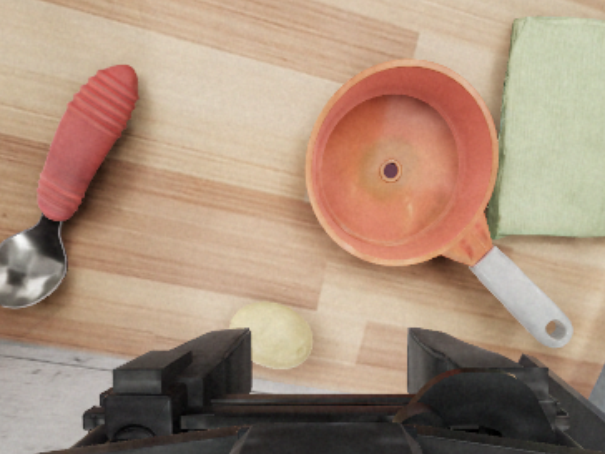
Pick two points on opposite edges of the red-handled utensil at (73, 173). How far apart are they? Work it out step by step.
Real size ≈ 13.3 cm
Endpoints: (7, 307), (128, 65)
Size in pixels = √((128 - 7)² + (307 - 65)²) = 271 px
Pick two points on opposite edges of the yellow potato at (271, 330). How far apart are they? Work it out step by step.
Real size ≈ 3.9 cm
Endpoints: (252, 302), (296, 365)
Size in pixels = √((296 - 252)² + (365 - 302)²) = 77 px
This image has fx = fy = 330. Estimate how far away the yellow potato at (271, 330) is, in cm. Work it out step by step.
Distance = focal length · real size / size in pixels = 330 · 3.9 / 77 = 16.7 cm
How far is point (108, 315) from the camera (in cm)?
18.4
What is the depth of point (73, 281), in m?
0.178
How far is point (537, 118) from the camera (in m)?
0.158
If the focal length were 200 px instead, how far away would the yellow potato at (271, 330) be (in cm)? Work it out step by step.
Distance = focal length · real size / size in pixels = 200 · 3.9 / 77 = 10.1 cm
